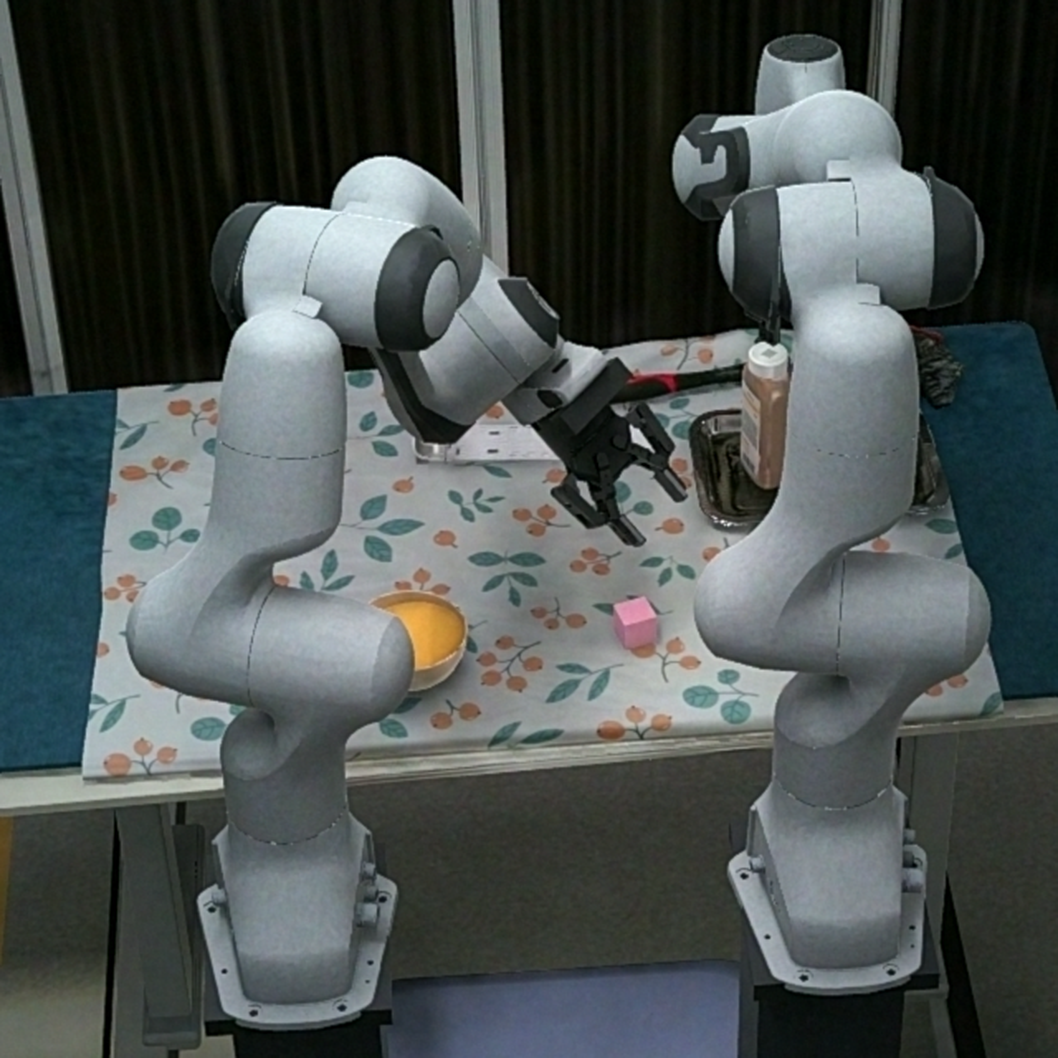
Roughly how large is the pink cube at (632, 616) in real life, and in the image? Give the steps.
Physical span ~ 4.9 cm
Endpoints: (628, 600), (641, 646)
Span in the image = sqrt((641 - 628)**2 + (646 - 600)**2) = 48 px
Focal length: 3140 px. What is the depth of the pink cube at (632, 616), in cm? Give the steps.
Depth = focal length * physical span / span in the image = 3140 * 4.9 / 48 = 320.5 cm
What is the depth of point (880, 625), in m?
2.687
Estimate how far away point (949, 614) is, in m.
2.686
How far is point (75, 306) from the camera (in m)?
3.645
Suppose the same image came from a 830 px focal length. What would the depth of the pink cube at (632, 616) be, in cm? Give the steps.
Depth = focal length * physical span / span in the image = 830 * 4.9 / 48 = 84.7 cm
